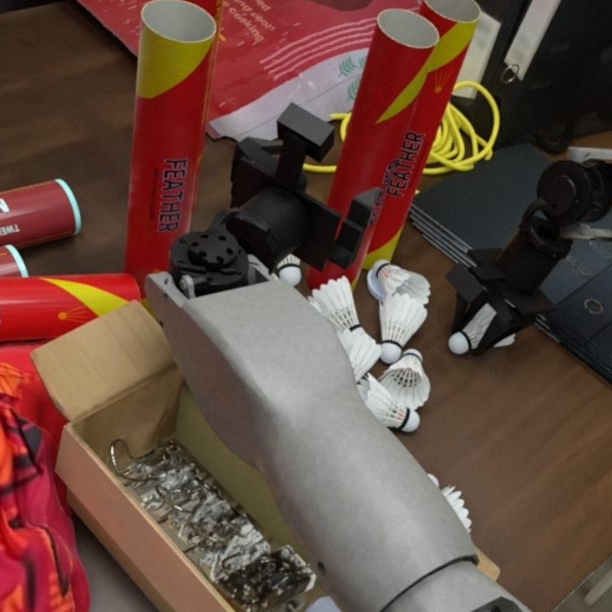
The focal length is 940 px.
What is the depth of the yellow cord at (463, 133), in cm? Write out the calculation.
True span: about 7.8 cm
Edge pixels: (442, 125), (493, 144)
Apparent span = sqrt((493 - 442)^2 + (144 - 125)^2) = 54 px
Depth = focal length * true span / apparent span = 940 * 7.8 / 54 = 135.8 cm
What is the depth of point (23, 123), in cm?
111.0
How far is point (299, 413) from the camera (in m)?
0.654
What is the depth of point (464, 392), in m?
1.073
